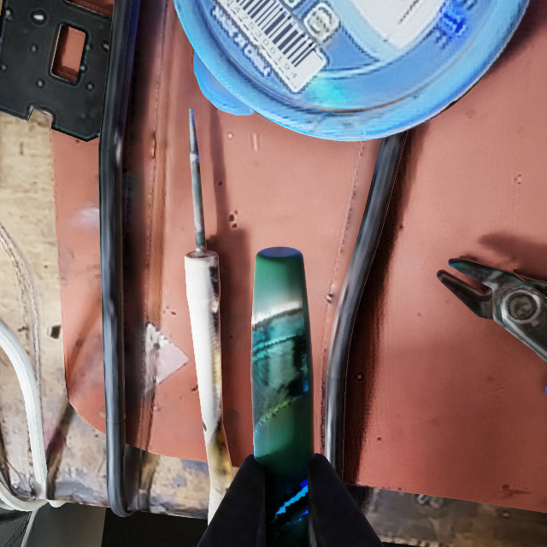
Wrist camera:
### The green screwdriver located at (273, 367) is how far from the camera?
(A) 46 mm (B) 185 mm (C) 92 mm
(C)

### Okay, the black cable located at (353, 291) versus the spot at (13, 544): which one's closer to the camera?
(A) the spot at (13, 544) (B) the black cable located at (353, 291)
(B)

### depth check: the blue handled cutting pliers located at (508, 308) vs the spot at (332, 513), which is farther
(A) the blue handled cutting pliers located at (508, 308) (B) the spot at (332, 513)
(A)

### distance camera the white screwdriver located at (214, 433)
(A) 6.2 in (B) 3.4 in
(A)

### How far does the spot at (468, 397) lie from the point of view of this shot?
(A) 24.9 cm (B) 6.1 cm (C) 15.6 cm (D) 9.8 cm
(C)

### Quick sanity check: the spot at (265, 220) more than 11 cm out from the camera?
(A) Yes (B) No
(A)

